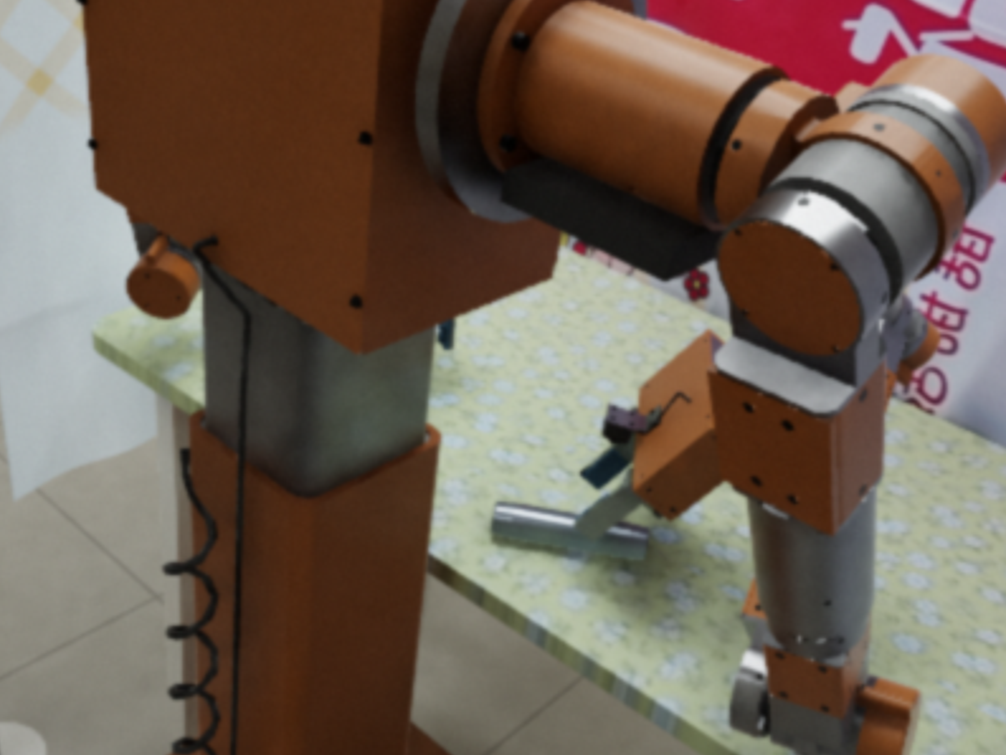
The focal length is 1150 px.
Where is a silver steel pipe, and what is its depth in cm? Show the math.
Location: (563, 533)
Edges: (492, 516), (648, 544)
Span in pixels = √((648 - 492)² + (544 - 516)²) = 158 px
Actual span ≈ 14.0 cm
Depth = focal length · actual span / span in pixels = 1150 · 14.0 / 158 = 101.9 cm
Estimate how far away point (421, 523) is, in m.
0.898
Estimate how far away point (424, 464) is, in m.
0.865
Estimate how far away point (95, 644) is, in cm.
181.7
